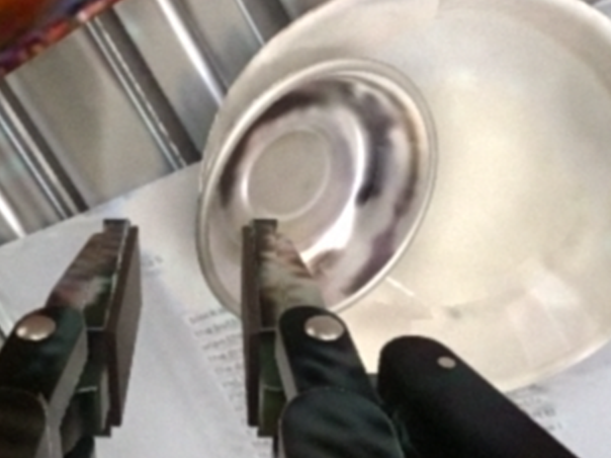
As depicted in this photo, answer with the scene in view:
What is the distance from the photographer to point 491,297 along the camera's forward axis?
18.5 cm

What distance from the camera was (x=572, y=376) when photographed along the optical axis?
0.210 metres

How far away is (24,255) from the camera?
0.212 m

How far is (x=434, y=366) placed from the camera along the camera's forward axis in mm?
94

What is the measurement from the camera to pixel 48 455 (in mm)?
66

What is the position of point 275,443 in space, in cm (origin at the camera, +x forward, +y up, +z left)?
(11.0, -3.2, 0.5)

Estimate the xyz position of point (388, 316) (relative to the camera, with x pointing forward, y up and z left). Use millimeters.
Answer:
(189, -22, -20)

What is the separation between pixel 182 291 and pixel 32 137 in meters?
0.066

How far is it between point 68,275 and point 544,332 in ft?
0.365

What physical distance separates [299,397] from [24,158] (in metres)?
0.160

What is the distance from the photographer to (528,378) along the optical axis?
17.2 cm

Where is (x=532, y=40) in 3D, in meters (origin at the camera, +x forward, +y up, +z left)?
(0.153, 0.040, -0.047)

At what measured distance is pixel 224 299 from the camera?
0.505 ft

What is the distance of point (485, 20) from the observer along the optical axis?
15.2 centimetres

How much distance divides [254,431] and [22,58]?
0.444ft

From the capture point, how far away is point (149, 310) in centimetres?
21.7

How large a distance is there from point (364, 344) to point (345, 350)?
9.1cm
